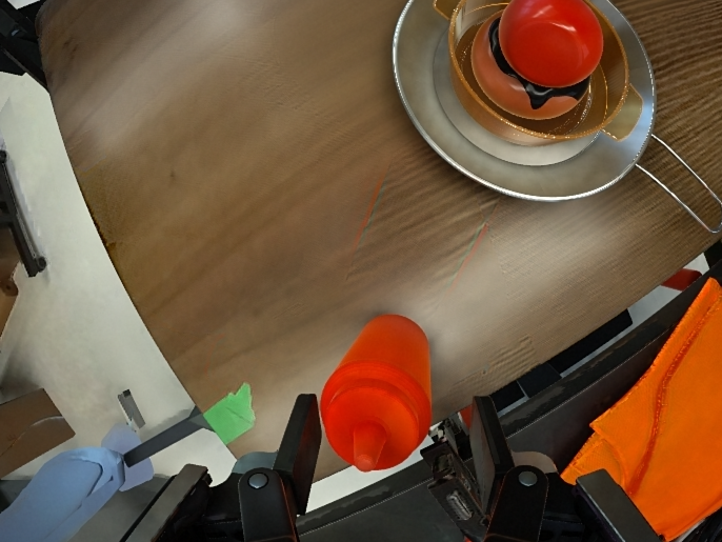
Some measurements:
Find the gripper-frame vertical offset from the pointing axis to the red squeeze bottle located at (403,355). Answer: The gripper should go 2.0 cm up.
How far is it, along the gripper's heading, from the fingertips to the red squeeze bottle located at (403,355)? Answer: The red squeeze bottle located at (403,355): 0.6 cm.
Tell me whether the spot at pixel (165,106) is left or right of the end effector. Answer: Left, as far as I can tell.
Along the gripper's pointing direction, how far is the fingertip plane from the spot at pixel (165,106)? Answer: About 9.9 cm, forward only.
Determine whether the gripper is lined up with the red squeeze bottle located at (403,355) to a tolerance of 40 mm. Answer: yes
